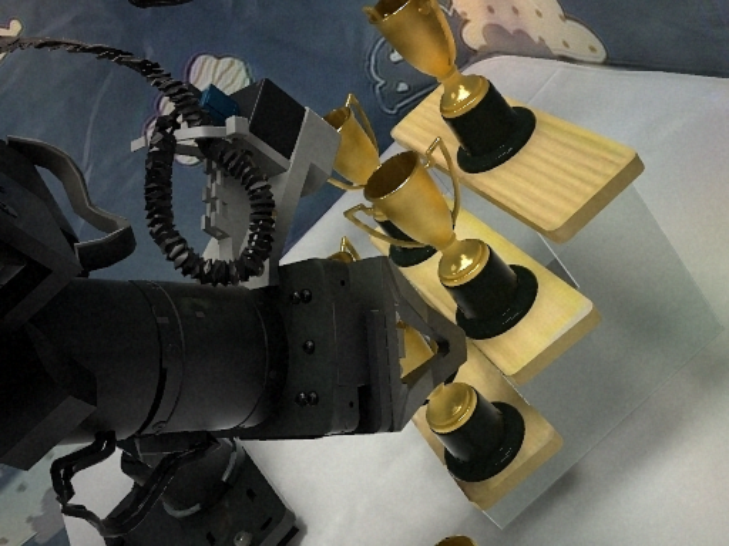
Question: what depth is the gold trophy at [399, 194] at
Answer: 39.2 centimetres.

Question: I'm trying to tell which is farther from the camera, the surface at [49, 381] or the surface at [369, 481].
Answer: The surface at [369, 481].

Question: How far off is the gold trophy at [399, 194] from the surface at [131, 344]?
Answer: 15.3 centimetres.

Question: In terms of depth, which comes first from the camera: the surface at [449, 353] or the surface at [321, 232]?
Answer: The surface at [449, 353].

Question: How far away does the surface at [484, 304] sit from the point where this was shot?
Answer: 43.0 centimetres.

Question: Tell me if the surface at [131, 344] is farther away than the surface at [241, 105].
Answer: No.

Question: need distance the surface at [49, 381] to the surface at [369, 481]
Answer: 35.7 centimetres.

